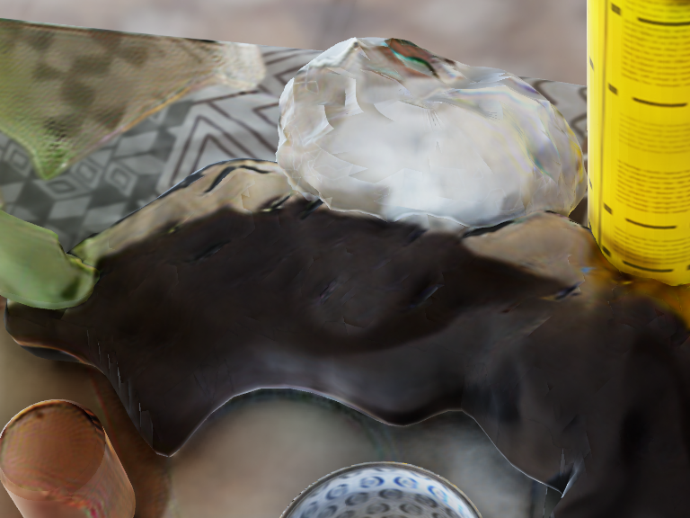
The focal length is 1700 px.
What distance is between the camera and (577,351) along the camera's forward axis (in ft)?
2.15

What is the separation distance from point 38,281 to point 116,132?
139 mm

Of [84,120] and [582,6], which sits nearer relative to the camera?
[84,120]

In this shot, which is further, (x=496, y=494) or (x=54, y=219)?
(x=54, y=219)

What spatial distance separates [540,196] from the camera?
27.56 inches

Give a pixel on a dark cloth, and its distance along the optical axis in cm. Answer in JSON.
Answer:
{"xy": [553, 308], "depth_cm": 66.3}

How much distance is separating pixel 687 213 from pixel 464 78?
0.406 ft

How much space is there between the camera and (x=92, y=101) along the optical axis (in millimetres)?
830

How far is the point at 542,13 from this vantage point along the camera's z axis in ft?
6.16

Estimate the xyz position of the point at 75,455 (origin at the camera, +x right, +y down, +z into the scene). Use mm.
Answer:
(-103, 75, 650)

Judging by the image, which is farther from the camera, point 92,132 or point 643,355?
point 92,132

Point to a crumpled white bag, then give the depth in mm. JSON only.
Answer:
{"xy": [495, 130], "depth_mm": 691}

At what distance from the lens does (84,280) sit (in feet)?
2.32

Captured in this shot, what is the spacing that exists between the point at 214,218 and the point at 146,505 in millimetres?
122

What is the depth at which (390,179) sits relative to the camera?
691 mm

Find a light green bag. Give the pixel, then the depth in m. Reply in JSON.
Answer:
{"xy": [63, 274], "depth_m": 0.703}

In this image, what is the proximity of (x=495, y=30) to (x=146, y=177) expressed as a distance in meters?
1.12

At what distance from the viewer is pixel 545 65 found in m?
1.84

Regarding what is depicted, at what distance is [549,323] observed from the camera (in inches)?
25.94

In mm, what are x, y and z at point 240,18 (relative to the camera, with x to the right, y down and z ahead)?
(-119, -273, 1923)
